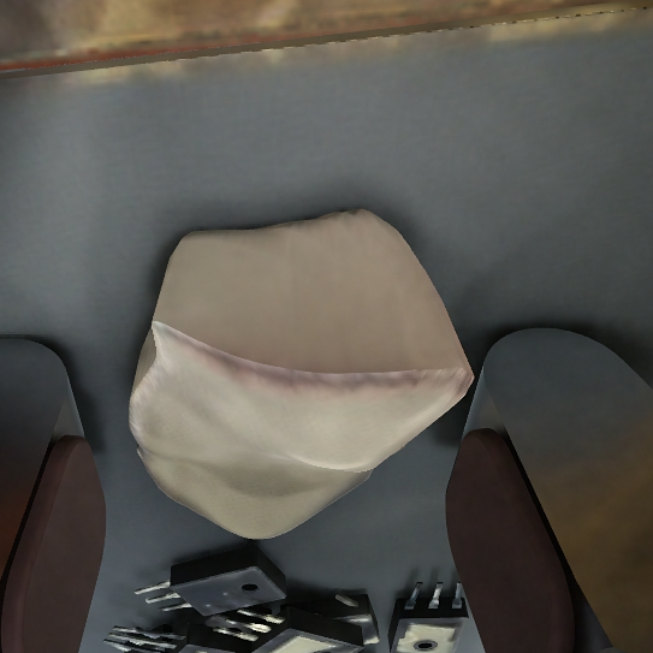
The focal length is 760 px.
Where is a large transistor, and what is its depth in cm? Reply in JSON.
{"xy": [303, 627], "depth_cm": 16.4}
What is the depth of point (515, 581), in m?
0.095
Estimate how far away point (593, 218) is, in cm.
10.0
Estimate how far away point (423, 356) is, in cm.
7.4
